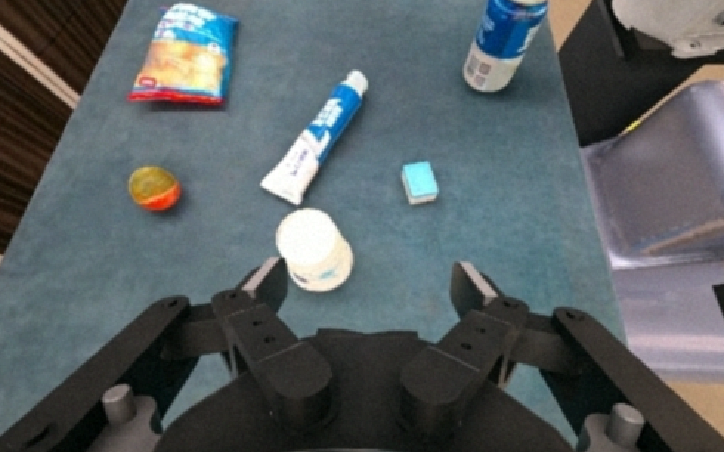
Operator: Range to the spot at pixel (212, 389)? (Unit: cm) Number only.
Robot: 27.4
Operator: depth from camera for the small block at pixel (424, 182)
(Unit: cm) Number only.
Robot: 33.7
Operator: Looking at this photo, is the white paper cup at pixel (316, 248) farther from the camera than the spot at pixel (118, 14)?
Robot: no
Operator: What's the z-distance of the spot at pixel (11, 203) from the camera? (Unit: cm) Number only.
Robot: 60.0
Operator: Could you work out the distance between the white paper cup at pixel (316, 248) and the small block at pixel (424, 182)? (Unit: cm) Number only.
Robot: 15.9
